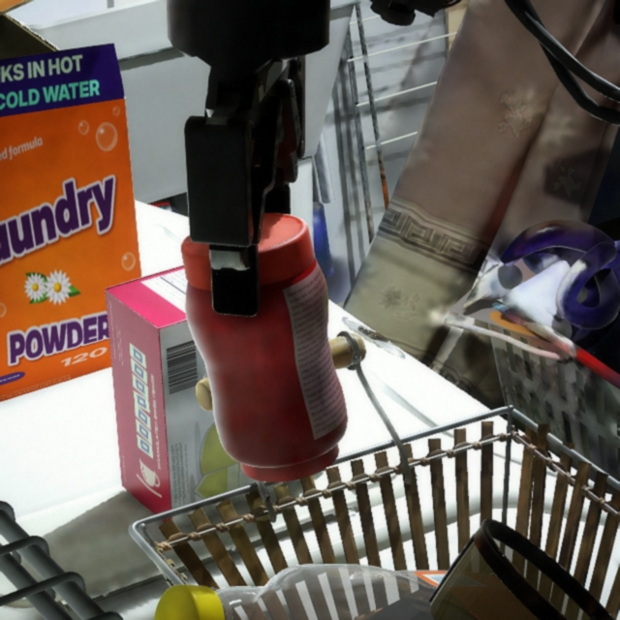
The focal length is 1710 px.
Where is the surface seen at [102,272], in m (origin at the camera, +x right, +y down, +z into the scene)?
(-0.155, -0.028, 1.282)

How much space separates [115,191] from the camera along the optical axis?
4.154ft

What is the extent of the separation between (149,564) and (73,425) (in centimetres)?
20.8

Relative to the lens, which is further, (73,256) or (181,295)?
(73,256)

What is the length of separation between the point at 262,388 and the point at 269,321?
38 mm

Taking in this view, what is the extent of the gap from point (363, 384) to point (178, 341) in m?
0.113

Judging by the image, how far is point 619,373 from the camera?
8.964 ft

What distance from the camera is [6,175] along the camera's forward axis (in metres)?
1.210

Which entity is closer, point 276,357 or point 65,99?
point 276,357

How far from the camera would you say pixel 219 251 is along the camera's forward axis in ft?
2.537

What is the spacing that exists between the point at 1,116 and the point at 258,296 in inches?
18.08

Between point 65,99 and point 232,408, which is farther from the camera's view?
point 65,99

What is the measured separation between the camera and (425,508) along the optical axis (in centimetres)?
111.7

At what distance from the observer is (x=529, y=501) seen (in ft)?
3.332

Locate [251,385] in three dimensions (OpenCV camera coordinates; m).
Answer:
(-0.028, 0.036, 0.822)

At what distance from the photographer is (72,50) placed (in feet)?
3.972

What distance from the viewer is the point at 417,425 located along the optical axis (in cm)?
122.0
